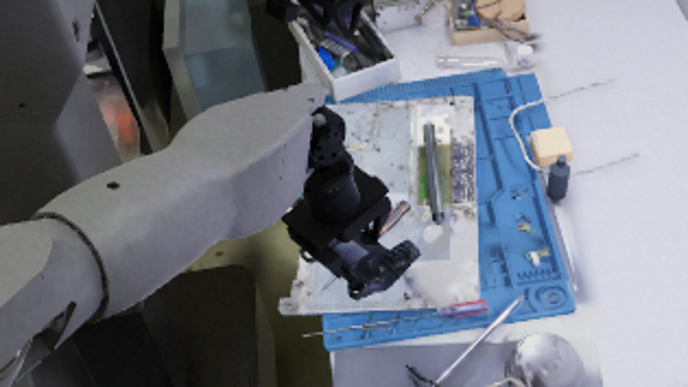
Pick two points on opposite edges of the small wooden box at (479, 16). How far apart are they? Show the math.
Physical size ~ 12.1 cm
Endpoints: (450, 20), (526, 11)
Size in the image = sqrt((526 - 450)**2 + (20 - 11)**2) = 77 px
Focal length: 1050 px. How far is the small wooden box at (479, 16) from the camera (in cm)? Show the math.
Depth = focal length * physical size / size in the image = 1050 * 12.1 / 77 = 165.0 cm
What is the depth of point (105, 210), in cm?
80.1
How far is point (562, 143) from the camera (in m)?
1.411
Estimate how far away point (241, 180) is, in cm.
90.6
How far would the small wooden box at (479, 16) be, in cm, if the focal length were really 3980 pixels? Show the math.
Depth = focal length * physical size / size in the image = 3980 * 12.1 / 77 = 625.4 cm
